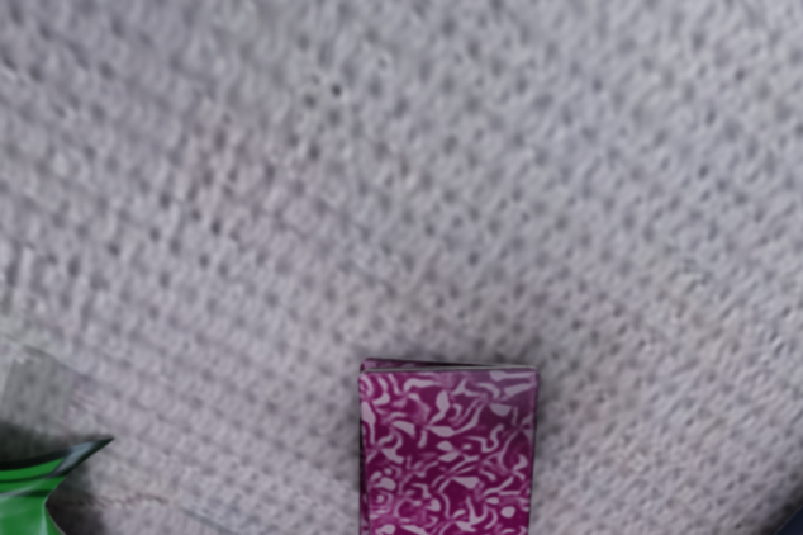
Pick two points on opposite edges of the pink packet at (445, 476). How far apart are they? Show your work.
Physical size ≈ 5.7 cm
Opposite edges: (364, 477), (531, 475)
Apparent size = sqrt((531 - 364)^2 + (477 - 475)^2) = 167 px
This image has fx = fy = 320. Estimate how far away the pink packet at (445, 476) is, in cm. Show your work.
Distance from the camera = focal length * physical size / apparent size = 320 * 5.7 / 167 = 10.9 cm
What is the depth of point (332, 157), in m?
0.091
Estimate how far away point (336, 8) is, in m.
0.082
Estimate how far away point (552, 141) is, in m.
0.090
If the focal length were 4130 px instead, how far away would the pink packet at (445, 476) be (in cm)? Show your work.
Distance from the camera = focal length * physical size / apparent size = 4130 * 5.7 / 167 = 141.0 cm
